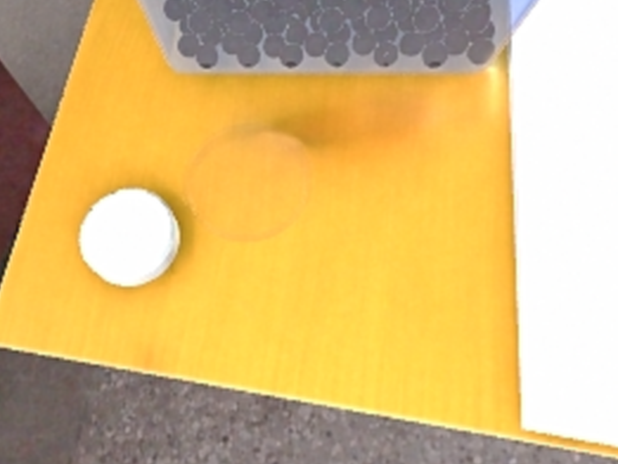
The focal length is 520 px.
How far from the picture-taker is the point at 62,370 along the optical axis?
0.723m

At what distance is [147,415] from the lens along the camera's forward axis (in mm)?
717

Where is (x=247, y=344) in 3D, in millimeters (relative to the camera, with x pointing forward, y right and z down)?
(254, -33, 56)

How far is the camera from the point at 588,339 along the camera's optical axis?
259mm

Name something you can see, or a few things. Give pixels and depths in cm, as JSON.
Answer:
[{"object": "transparent round lid", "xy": [264, 183], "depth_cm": 28.4}, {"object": "white cap", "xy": [119, 235], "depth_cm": 25.6}]

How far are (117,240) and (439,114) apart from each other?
19.0 centimetres

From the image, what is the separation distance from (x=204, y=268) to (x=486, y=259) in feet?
0.462

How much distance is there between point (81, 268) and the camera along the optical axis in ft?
0.863

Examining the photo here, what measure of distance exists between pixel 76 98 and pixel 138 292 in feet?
0.442

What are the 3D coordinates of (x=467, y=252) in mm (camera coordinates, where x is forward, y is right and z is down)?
(278, 75, 10)

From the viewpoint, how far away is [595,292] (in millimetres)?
267

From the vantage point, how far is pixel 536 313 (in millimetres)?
261

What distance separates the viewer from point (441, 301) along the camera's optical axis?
26.8cm

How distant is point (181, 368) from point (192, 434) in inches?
20.64

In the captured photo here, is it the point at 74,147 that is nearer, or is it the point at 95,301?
the point at 95,301

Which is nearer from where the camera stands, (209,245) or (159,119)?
(209,245)

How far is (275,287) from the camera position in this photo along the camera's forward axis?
266mm

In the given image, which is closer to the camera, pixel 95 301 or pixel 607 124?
pixel 95 301
